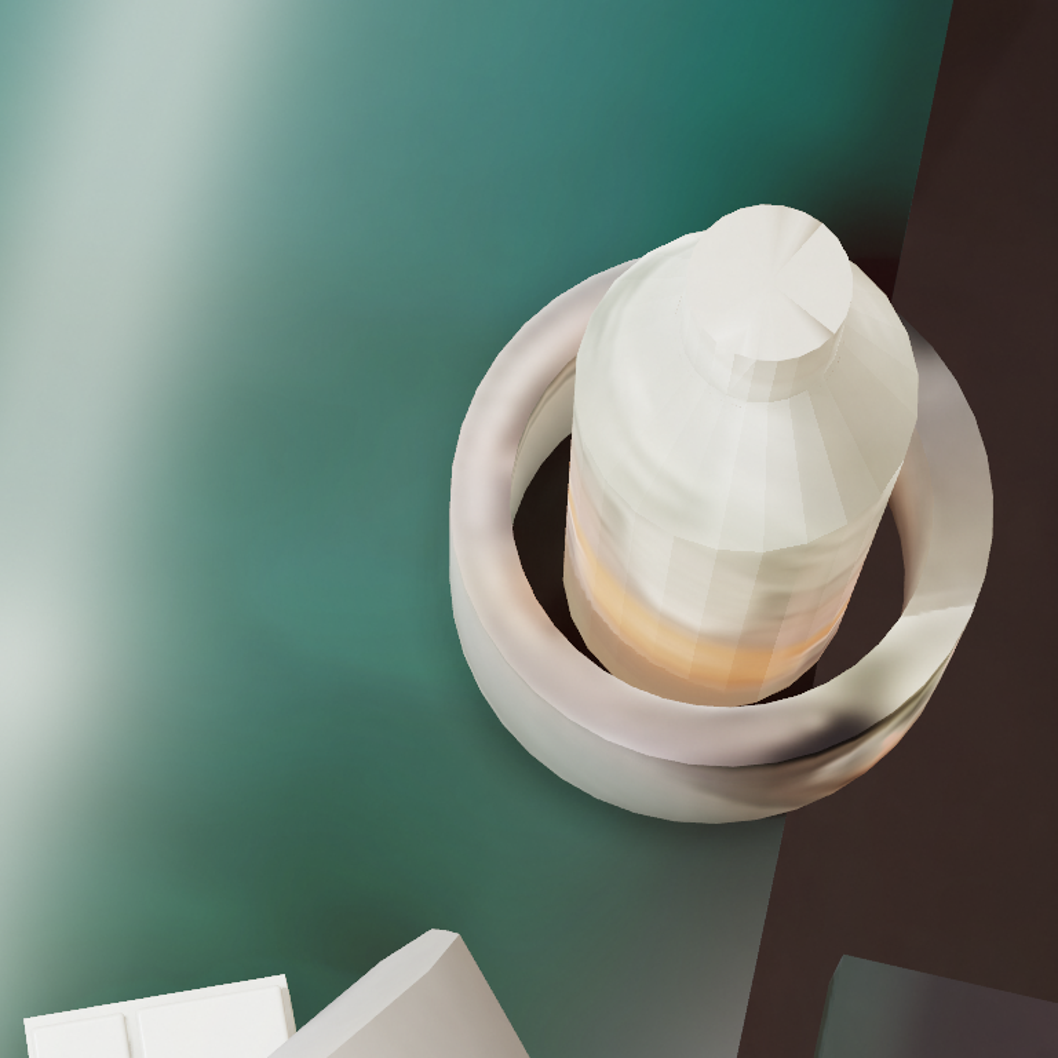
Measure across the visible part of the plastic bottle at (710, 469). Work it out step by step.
True size: about 5.4 cm
Edges: (571, 440), (885, 507)
Size in the image = sqrt((885 - 571)^2 + (507 - 440)^2) = 321 px
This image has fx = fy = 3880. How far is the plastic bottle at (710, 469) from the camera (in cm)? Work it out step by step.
Distance from the camera = focal length * true size / size in the image = 3880 * 5.4 / 321 = 65.3 cm
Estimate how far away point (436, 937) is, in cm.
59.6
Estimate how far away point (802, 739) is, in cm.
70.0
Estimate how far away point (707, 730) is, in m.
0.70
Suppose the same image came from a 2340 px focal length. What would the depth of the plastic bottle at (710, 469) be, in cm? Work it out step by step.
Distance from the camera = focal length * true size / size in the image = 2340 * 5.4 / 321 = 39.4 cm
